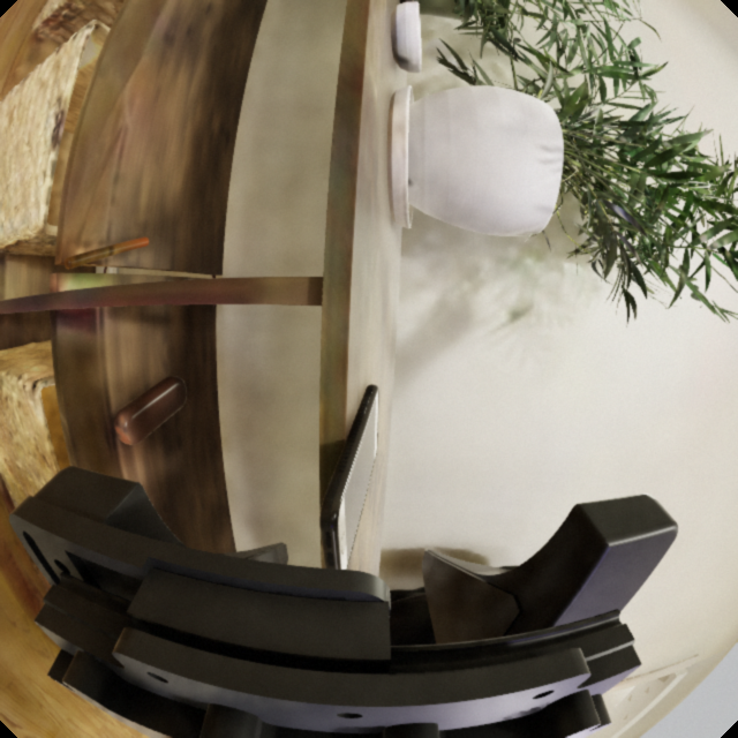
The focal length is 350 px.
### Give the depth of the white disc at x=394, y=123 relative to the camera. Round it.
About 26 cm

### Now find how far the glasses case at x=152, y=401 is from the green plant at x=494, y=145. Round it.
About 48 cm

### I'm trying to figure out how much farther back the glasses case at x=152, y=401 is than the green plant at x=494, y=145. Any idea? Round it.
About 15 cm

